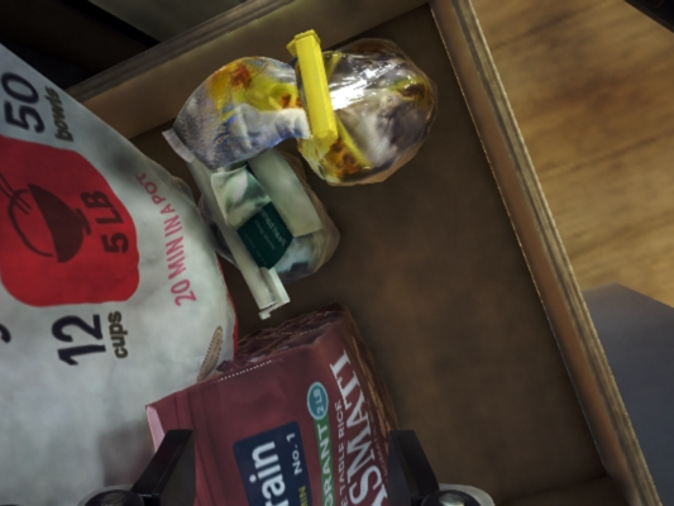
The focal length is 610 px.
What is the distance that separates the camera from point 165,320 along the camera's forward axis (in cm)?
27.0

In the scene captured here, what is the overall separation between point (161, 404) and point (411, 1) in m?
0.28

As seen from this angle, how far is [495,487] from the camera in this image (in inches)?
15.26

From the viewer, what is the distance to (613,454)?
1.056 ft

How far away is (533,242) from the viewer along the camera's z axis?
0.32m

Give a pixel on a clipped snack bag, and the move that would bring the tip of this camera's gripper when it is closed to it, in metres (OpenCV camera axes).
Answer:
[245,104], offset (-0.028, -0.124, 0.101)

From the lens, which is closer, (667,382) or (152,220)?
(152,220)

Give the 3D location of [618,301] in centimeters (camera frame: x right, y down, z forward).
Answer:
(42.9, 7.4, 94.7)

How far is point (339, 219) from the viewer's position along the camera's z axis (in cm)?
39.4

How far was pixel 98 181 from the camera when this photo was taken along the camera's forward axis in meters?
0.26

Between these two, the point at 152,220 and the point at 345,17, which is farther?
the point at 345,17

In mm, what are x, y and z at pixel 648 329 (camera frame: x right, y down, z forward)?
(378, 93, 757)

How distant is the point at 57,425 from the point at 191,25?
0.901ft

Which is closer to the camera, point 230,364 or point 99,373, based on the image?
point 99,373

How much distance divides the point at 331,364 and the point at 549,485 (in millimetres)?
179

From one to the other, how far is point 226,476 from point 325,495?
0.205ft

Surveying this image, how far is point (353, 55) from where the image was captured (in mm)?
312

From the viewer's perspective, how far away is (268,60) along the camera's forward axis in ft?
0.93
